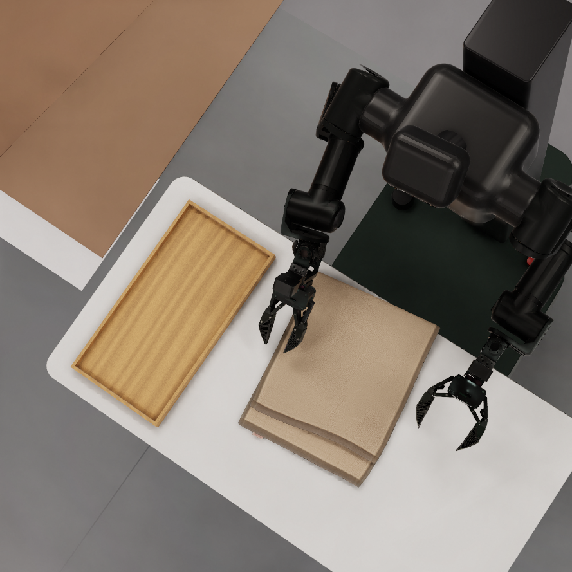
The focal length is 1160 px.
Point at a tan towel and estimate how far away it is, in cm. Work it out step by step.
Position in the image: (375, 350)
Endpoints: (300, 456), (378, 298)
Span in pixels = sqrt((378 - 300)^2 + (456 - 298)^2) = 176 px
Actual span ≈ 41.7 cm
Distance = focal length * actual span / span in pixels = 1160 * 41.7 / 176 = 274.8 cm
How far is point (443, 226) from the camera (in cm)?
327.6
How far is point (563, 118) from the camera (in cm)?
362.1
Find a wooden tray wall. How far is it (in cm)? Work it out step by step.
Position in the image: (185, 208)
Endpoints: (72, 368), (191, 200)
Span in pixels = sqrt((191 - 72)^2 + (368 - 200)^2) = 206 px
Actual span ≈ 49.8 cm
Distance = focal length * actual span / span in pixels = 1160 * 49.8 / 206 = 280.4 cm
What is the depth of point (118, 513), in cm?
354.9
